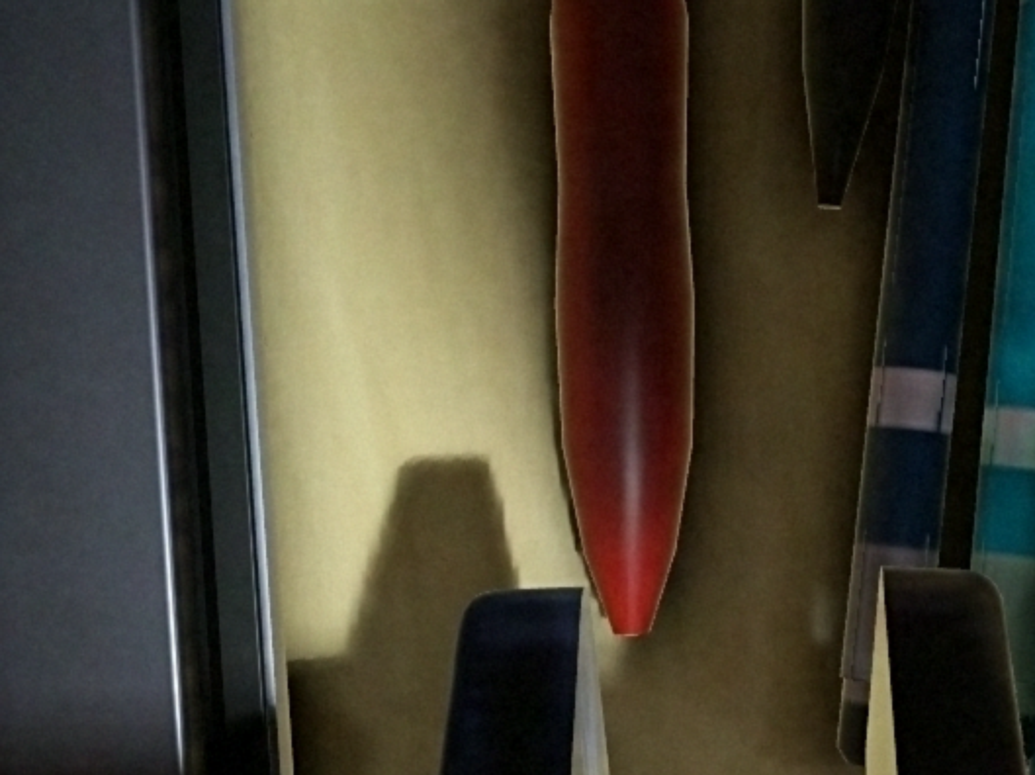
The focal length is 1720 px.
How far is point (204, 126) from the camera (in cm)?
13.4
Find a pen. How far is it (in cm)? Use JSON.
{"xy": [846, 77], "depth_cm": 14.2}
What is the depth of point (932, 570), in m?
0.099
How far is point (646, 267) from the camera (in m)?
0.138
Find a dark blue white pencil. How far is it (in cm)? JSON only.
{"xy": [897, 427], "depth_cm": 14.2}
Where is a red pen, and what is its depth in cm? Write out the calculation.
Pixel: (650, 286)
Opposite edges: (555, 318), (694, 316)
Size in pixels = sqrt((694 - 555)**2 + (318 - 316)**2) = 139 px
Real size ~ 1.1 cm
Depth = focal length * real size / size in pixels = 1720 * 1.1 / 139 = 13.6 cm
